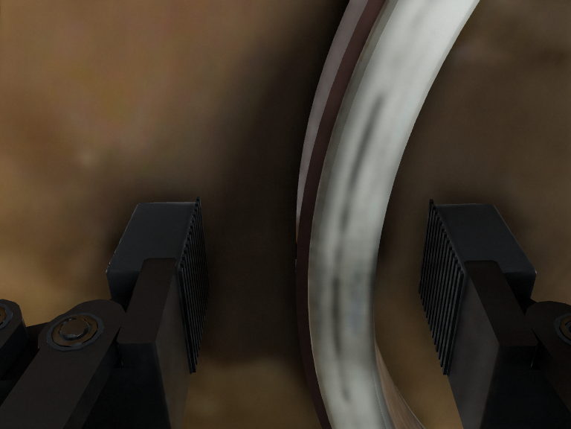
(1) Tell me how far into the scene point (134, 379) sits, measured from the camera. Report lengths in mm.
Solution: 61 millimeters
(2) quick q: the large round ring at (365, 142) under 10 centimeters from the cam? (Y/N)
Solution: Y
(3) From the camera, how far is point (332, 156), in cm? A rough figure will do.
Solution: 7 centimeters
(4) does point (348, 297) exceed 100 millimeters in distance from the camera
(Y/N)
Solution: N
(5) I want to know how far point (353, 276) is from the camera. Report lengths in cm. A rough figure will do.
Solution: 7 centimeters
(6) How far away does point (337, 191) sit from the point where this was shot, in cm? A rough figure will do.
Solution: 7 centimeters
